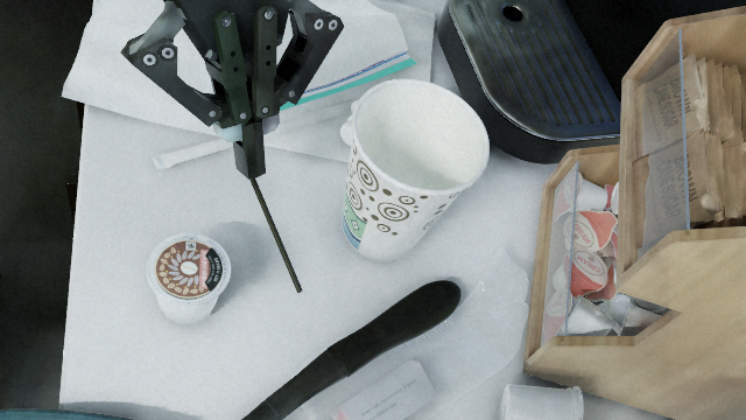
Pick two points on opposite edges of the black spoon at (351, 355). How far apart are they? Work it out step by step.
Physical span: about 2.1 cm
Opposite edges: (341, 339), (360, 368)
Span in pixels = sqrt((360 - 341)^2 + (368 - 339)^2) = 35 px
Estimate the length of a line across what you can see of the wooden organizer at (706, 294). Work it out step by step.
Physical span: about 23.4 cm
Opposite edges: (634, 62), (634, 407)
Span in pixels = 407 - 62 = 345 px
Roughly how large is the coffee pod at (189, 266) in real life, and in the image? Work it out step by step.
Physical span: about 5.4 cm
Opposite edges: (163, 311), (208, 237)
Span in pixels = sqrt((208 - 163)^2 + (311 - 237)^2) = 87 px
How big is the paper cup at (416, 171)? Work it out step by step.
Physical span: about 12.0 cm
Opposite edges: (408, 251), (426, 81)
Span in pixels = sqrt((426 - 408)^2 + (251 - 81)^2) = 171 px
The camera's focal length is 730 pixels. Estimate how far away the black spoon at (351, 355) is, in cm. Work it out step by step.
Depth = focal length * physical span / span in pixels = 730 * 2.1 / 35 = 43.8 cm
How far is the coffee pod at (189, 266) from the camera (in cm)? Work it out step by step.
Depth = focal length * physical span / span in pixels = 730 * 5.4 / 87 = 45.3 cm
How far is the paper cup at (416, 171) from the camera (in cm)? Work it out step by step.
Depth = focal length * physical span / span in pixels = 730 * 12.0 / 171 = 51.2 cm
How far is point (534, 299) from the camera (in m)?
0.533
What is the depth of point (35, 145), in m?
1.503
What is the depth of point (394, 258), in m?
0.529
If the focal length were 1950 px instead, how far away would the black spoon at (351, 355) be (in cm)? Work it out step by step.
Depth = focal length * physical span / span in pixels = 1950 * 2.1 / 35 = 117.0 cm
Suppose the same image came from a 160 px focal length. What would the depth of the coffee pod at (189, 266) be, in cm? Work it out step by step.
Depth = focal length * physical span / span in pixels = 160 * 5.4 / 87 = 9.9 cm
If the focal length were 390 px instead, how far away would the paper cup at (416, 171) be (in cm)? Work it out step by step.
Depth = focal length * physical span / span in pixels = 390 * 12.0 / 171 = 27.4 cm
